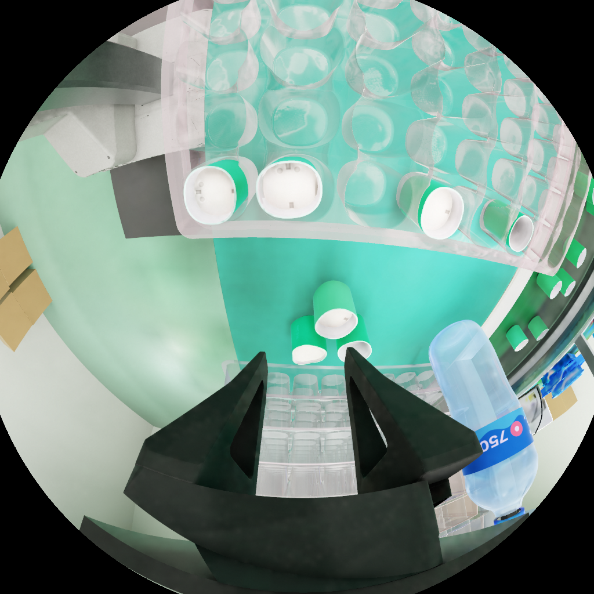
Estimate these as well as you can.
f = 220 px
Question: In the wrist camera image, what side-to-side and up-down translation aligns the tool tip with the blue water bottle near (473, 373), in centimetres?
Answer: right 15.6, down 5.0

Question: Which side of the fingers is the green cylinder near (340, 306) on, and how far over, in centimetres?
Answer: right 2.3

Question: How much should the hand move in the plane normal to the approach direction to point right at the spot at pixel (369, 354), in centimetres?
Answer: right 5.5, down 4.5

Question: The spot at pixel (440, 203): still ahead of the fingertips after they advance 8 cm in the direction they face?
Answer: No.

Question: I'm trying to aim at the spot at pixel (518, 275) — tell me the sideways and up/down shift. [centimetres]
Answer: right 24.1, up 2.8

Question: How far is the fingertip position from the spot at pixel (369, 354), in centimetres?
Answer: 8.6

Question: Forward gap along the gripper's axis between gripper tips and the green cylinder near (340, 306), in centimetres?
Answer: 4.0

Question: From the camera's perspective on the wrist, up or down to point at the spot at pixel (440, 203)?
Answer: up

